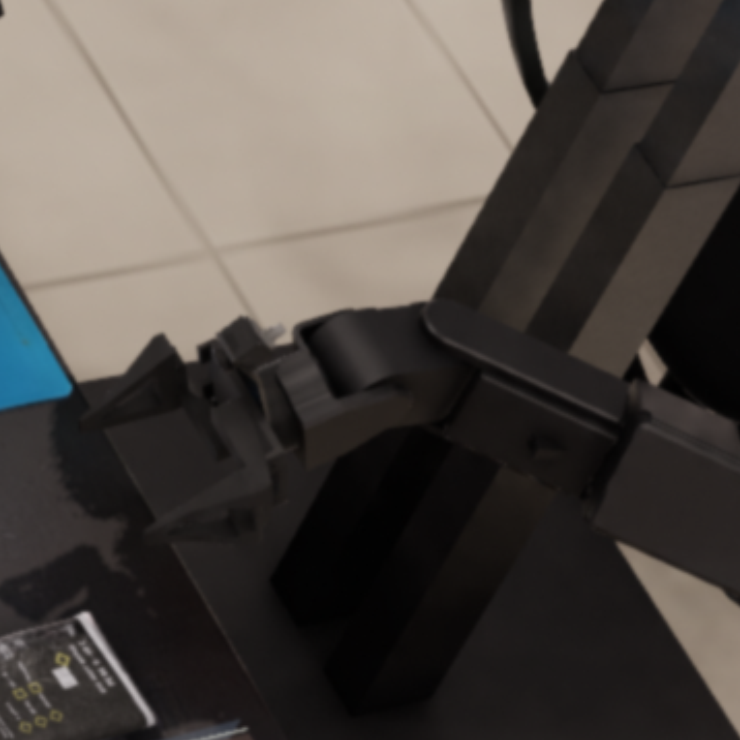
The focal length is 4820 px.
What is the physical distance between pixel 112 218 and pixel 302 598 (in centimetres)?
71.2

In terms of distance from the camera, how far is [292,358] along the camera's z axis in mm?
3118

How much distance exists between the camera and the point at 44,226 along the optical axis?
4.473 metres

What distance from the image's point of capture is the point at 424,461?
12.484 feet

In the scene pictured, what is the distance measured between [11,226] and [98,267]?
3.49 inches

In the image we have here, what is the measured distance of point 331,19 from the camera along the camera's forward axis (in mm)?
4817

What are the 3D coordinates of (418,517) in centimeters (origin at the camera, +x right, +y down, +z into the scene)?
(3.8, 11.5, 376.0)

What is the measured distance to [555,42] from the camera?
4922 millimetres

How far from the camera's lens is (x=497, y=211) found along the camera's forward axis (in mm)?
3619

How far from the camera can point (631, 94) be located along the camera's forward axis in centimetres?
351.6

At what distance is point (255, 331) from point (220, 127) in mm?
1623

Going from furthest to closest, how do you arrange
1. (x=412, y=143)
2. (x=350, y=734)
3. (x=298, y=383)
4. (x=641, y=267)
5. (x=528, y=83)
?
(x=412, y=143) > (x=528, y=83) > (x=350, y=734) > (x=641, y=267) > (x=298, y=383)

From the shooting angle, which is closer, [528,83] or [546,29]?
[528,83]

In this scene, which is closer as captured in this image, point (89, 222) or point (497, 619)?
point (497, 619)

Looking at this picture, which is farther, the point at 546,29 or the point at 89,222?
the point at 546,29

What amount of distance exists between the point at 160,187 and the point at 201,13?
259 mm

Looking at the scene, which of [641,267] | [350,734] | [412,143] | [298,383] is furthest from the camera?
[412,143]

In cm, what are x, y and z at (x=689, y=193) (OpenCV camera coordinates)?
(23.0, -12.7, 347.3)

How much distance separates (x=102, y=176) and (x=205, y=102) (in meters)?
0.172

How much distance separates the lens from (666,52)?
3.500m

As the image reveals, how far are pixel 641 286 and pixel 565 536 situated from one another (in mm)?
594

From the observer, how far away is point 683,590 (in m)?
4.467

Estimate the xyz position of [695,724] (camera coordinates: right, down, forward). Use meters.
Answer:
(0.272, 0.296, 4.016)
